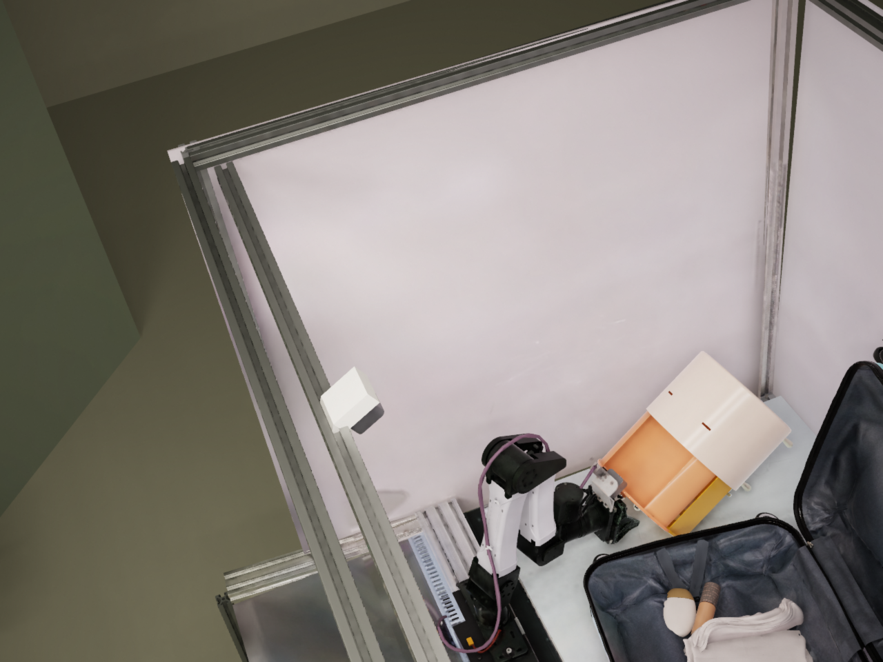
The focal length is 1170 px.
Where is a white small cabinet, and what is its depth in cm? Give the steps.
Pixel: (684, 449)
Endpoints: (640, 509), (752, 392)
Apparent span = sqrt((752 - 640)^2 + (509 - 392)^2) = 162 px
Real span ≈ 32.2 cm
Depth = focal length * real span / apparent span = 1170 * 32.2 / 162 = 232.6 cm
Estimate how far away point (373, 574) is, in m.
2.383
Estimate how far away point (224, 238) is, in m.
1.888
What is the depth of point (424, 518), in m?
2.472
